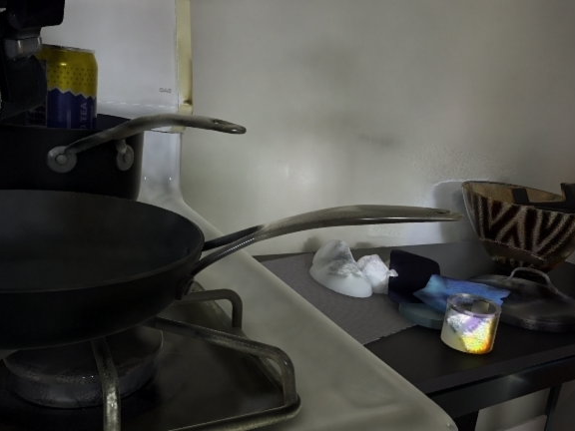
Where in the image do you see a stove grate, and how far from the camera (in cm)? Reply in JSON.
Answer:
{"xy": [284, 361], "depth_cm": 31.8}

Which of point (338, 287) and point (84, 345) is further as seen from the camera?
point (338, 287)

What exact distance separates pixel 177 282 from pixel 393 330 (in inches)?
23.07

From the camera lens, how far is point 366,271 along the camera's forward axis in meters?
1.001

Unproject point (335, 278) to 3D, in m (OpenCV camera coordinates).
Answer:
(0.087, 0.114, 0.985)

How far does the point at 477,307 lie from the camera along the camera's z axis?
85.8cm

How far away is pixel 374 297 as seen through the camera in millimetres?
966

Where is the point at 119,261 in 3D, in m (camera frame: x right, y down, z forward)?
(-0.126, 0.035, 0.418)

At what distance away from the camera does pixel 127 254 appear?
42.4 centimetres

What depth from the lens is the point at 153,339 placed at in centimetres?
36.7

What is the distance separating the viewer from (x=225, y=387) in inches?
14.34

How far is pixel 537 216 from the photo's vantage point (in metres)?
1.081

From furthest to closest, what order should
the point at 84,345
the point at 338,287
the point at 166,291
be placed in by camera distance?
1. the point at 338,287
2. the point at 84,345
3. the point at 166,291

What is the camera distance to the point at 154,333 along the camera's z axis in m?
0.375

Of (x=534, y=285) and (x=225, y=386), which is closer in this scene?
(x=225, y=386)

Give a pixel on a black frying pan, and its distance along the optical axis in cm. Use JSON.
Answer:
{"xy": [151, 255], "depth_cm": 41.7}

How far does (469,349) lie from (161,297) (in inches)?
24.10

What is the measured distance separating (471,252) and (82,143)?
108.7 cm

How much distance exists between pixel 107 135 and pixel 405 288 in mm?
656
